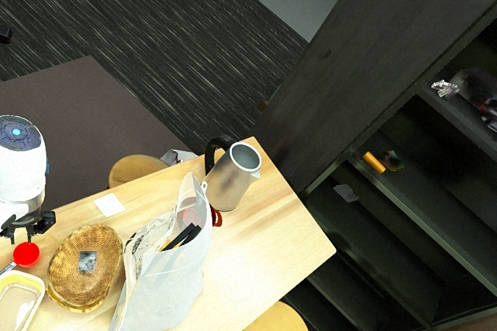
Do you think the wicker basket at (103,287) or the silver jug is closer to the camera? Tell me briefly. The wicker basket sits closer.
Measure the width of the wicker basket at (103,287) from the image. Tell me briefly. Somewhere near 16.2cm.
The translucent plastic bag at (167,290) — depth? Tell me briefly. Maybe 77.5cm.
